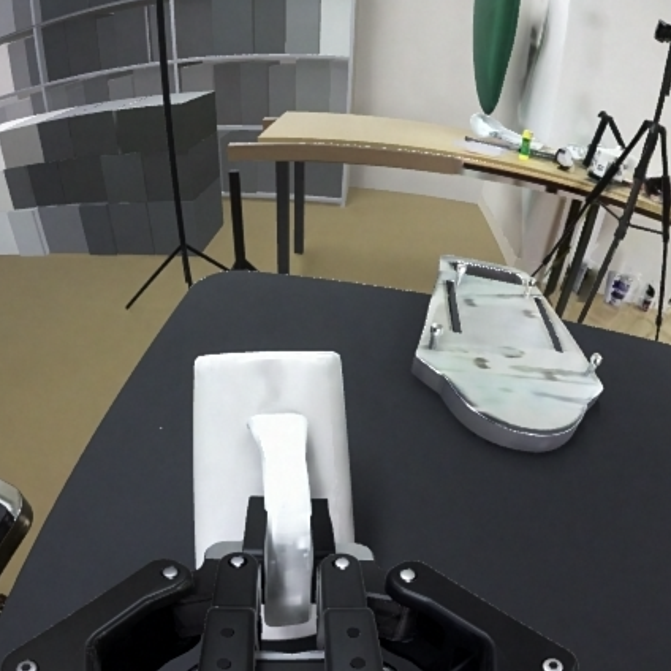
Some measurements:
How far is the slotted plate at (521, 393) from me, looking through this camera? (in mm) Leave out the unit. 349
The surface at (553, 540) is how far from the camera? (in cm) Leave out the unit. 26.4
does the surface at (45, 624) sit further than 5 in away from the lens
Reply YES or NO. YES
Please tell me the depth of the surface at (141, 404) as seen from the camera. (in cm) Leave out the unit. 33.5
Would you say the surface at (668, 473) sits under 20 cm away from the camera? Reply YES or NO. NO
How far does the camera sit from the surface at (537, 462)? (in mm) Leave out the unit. 319
